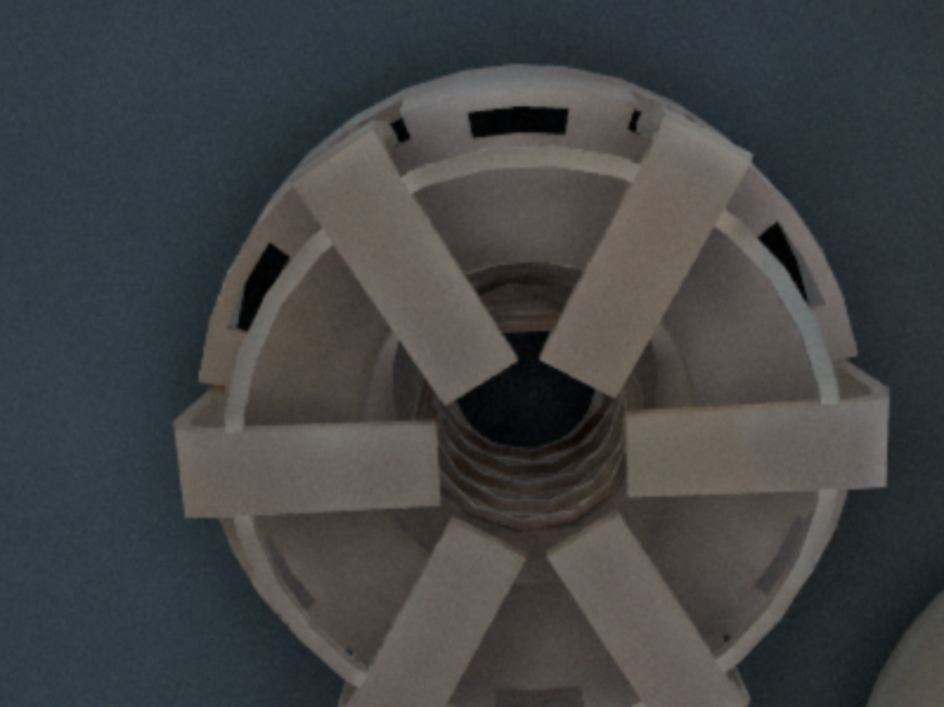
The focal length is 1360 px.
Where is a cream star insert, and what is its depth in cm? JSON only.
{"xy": [618, 313], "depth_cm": 11.6}
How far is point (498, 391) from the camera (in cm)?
14.9
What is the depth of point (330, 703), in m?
0.159
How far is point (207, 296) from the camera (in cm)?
14.6
